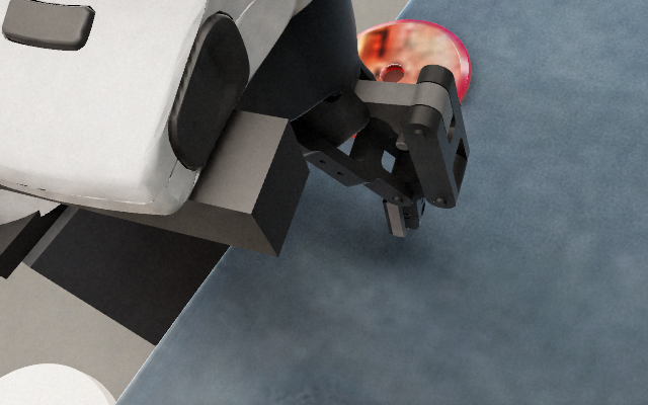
Q1. Which has the larger distance to the camera, point 133,63 or point 387,132? Reply in plain English.
A1. Of point 133,63 and point 387,132, the one sitting further away is point 387,132.

Q2. Compare the depth of point 353,103 and point 74,217; which is closer to the camera? Reply in plain English.
A2. Point 353,103 and point 74,217 differ in depth, and the closer of them is point 353,103.

Q3. Depth to point 459,297, please. Reply in plain English.
A3. In this image, the depth of point 459,297 is roughly 13.8 inches.

Q4. Estimate the camera's range to point 434,384. Reply in plain English.
A4. Measured from the camera, point 434,384 is 13.1 inches away.

Q5. Work out how far point 262,233 is from the camera's viewpoint. Reply in plain English.
A5. Point 262,233 is at a depth of 6.1 inches.

